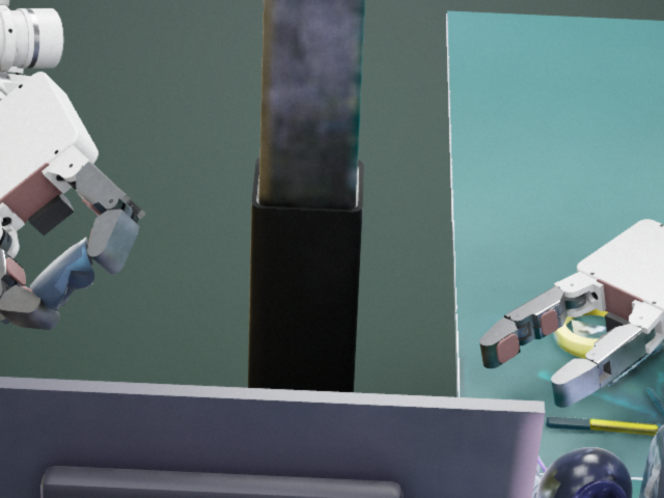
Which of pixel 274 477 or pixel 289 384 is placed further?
pixel 289 384

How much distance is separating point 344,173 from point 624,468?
2.427 ft

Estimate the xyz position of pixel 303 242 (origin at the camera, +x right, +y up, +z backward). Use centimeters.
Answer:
(-3.7, 0.9, -300.4)

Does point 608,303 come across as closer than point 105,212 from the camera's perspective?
No

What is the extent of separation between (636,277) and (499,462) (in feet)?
2.38

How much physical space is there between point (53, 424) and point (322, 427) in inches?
9.02

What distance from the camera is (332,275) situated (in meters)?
3.03

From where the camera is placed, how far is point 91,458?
2.01m

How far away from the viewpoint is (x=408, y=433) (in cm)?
198.9

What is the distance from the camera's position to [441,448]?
2.00m

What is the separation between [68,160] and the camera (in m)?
2.30

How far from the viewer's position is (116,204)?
2235mm

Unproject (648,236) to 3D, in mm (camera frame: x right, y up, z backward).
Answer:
(372, 15, -2745)

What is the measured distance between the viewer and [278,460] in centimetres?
200.8

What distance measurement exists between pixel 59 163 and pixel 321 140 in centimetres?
68.2

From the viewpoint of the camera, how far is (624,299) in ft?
8.75

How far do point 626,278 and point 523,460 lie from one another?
71.8 cm

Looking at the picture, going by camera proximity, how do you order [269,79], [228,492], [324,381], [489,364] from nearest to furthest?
[228,492]
[489,364]
[269,79]
[324,381]

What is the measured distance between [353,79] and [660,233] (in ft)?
1.42

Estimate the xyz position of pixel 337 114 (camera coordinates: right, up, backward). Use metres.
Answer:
(0.007, 0.168, -2.919)

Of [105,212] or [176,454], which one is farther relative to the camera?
[105,212]

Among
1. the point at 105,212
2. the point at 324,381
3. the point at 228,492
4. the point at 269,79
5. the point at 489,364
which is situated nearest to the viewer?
the point at 228,492

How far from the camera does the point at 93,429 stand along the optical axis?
199.6 cm
